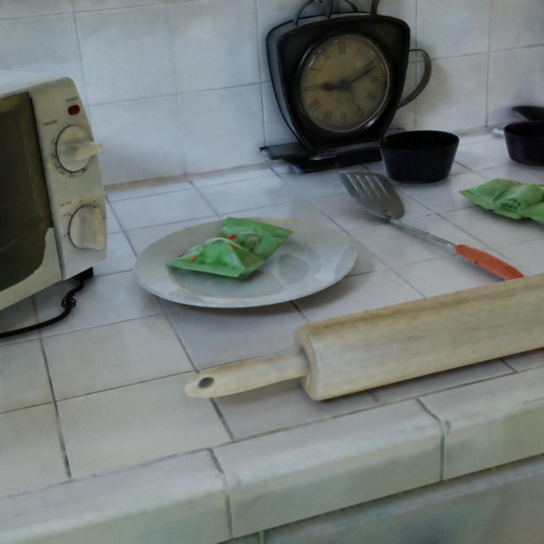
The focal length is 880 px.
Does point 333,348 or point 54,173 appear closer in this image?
point 333,348

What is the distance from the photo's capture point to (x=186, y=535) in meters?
0.566

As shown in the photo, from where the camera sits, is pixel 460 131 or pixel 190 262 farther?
pixel 460 131

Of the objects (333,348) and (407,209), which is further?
(407,209)

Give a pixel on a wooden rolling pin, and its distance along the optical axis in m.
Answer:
(447,343), 0.638 m

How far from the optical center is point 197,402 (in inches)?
25.60

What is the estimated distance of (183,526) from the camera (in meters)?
0.563

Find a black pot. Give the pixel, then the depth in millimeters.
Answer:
[411,151], 1038 millimeters

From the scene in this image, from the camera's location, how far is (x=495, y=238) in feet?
2.966

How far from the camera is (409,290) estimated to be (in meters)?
0.803

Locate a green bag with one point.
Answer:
[247,246]

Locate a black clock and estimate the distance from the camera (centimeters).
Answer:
[326,107], 110.7 centimeters

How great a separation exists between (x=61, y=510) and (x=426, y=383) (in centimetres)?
27.8

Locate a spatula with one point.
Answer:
(377, 208)

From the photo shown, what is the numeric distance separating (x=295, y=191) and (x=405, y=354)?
480 mm

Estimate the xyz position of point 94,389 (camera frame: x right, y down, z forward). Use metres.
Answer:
(-0.137, 0.091, 0.677)

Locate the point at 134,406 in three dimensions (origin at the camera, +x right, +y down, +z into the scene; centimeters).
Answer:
(-10.2, 10.0, 65.0)

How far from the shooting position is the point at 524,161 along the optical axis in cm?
110.8

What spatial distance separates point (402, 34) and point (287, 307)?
0.498 metres

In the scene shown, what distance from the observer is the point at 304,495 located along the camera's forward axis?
58.6 centimetres

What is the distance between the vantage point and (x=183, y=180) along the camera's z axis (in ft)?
3.745

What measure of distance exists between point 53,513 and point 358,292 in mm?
364
